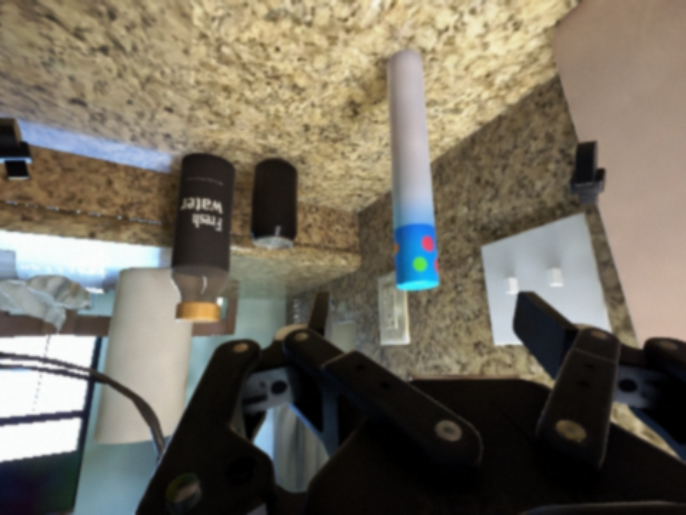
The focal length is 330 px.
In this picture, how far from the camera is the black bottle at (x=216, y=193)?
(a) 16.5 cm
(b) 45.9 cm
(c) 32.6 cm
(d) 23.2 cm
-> b
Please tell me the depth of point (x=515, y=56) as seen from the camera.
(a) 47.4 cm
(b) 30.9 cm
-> b
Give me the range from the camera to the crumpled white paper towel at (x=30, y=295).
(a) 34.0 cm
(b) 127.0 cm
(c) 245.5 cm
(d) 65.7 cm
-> d
